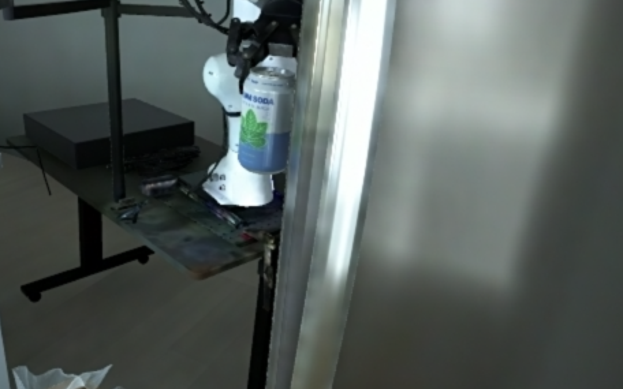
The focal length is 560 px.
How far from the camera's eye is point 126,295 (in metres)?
2.35

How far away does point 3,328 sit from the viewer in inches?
80.81

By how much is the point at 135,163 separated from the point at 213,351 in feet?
2.62

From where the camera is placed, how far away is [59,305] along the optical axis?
7.319ft

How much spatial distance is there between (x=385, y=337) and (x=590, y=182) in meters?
0.21

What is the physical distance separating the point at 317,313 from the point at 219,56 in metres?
1.00

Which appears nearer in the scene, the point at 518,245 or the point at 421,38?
the point at 421,38

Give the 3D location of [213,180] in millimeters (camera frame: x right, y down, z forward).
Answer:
(-264, -37, 1484)

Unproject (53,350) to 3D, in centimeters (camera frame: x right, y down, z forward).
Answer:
(-95.0, 57.5, 197.6)

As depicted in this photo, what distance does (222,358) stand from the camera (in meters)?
2.05

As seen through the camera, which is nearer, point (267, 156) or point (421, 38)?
point (421, 38)

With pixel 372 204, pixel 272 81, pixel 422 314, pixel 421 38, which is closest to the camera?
pixel 421 38

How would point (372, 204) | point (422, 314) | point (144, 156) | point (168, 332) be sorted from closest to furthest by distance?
1. point (372, 204)
2. point (422, 314)
3. point (144, 156)
4. point (168, 332)

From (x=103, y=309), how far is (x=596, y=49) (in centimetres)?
219.2

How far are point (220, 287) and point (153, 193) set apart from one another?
1.04 m

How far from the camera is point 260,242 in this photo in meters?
1.34

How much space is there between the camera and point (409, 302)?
48.9cm

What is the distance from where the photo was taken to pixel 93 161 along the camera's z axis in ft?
5.74

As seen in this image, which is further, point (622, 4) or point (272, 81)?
point (272, 81)

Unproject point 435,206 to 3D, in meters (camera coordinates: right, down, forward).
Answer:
(0.099, 0.010, 0.456)

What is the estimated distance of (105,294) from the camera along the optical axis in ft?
7.68

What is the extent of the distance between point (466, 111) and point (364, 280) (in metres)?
0.16

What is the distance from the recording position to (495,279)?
19.09 inches
